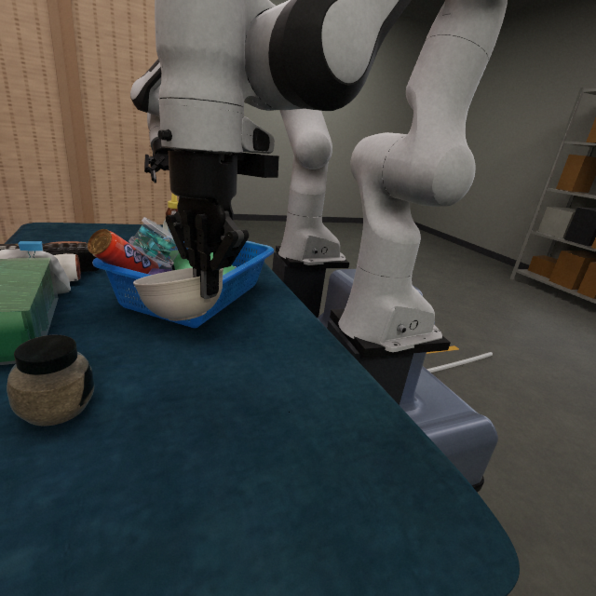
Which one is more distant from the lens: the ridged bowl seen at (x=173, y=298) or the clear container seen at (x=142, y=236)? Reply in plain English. It would be the clear container.
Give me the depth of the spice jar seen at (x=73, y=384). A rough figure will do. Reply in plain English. Close to 0.47 m.
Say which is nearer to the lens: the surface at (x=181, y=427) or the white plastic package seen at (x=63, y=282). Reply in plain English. It's the surface at (x=181, y=427).
